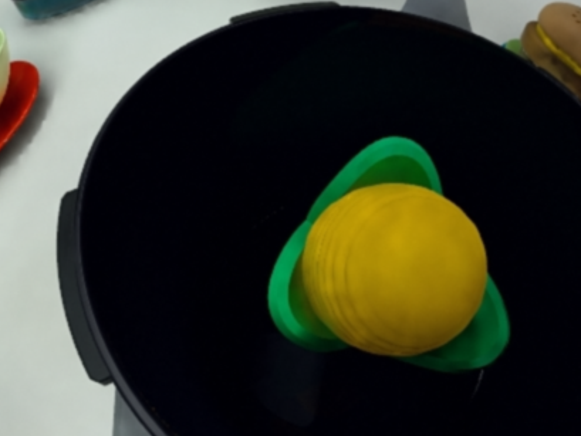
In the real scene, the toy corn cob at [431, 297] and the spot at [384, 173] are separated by 3.5cm, point to point.
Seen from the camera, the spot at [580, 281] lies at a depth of 7.5cm.
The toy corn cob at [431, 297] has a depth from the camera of 5.0cm.
